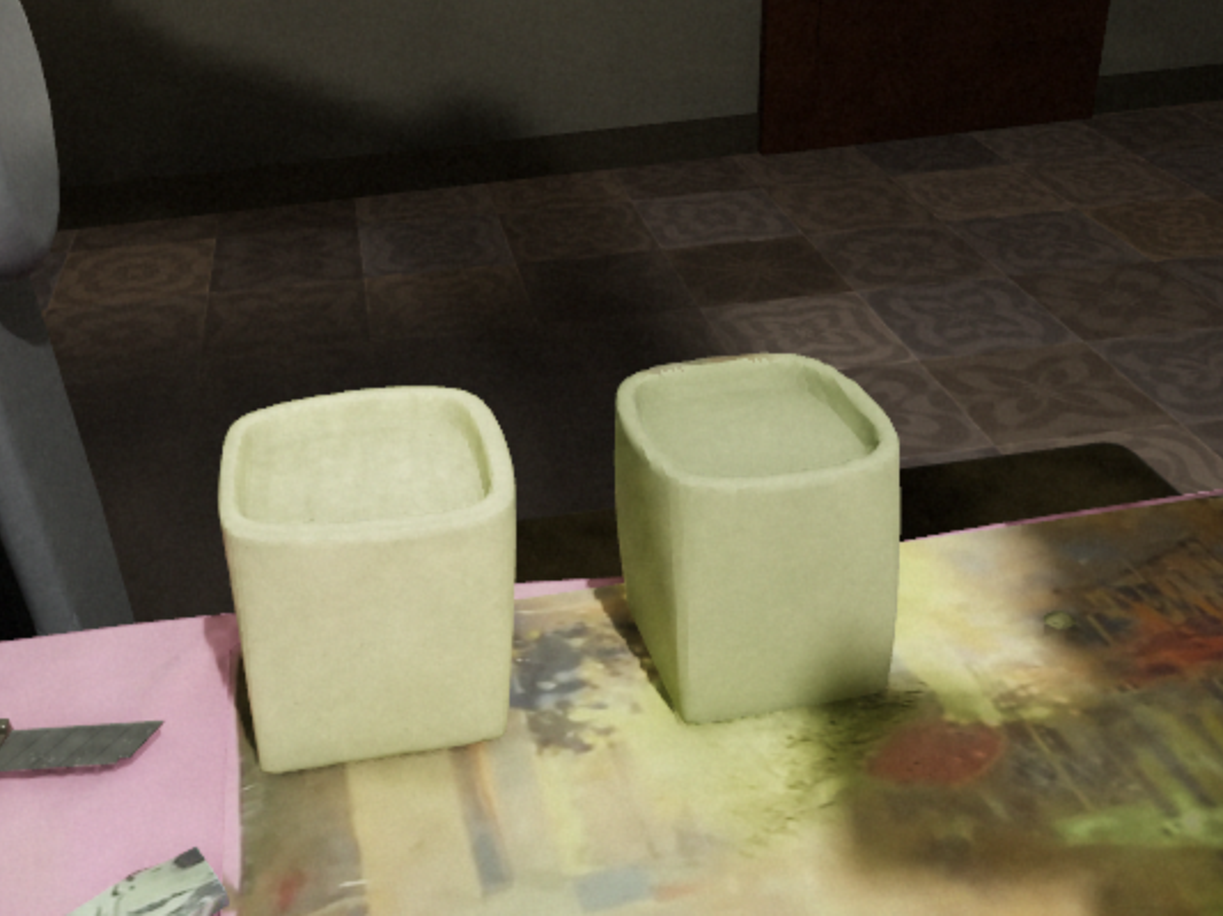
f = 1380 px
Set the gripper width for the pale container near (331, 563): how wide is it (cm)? I'd say 8.1 cm.
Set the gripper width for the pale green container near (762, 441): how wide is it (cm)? I'd say 9.2 cm.
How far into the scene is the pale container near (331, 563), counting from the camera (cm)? 38.4 cm.
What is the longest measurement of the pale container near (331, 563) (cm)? That's around 11.5 cm.
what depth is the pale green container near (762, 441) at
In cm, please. I'd estimate 43.6 cm.
